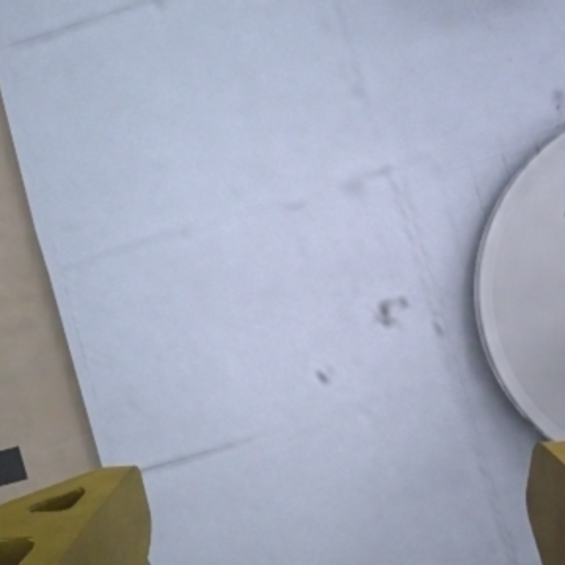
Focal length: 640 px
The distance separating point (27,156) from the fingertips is 33.1 centimeters.
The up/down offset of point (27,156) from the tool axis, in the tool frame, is 3.7 centimeters down.
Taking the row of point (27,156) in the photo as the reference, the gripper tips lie below it.
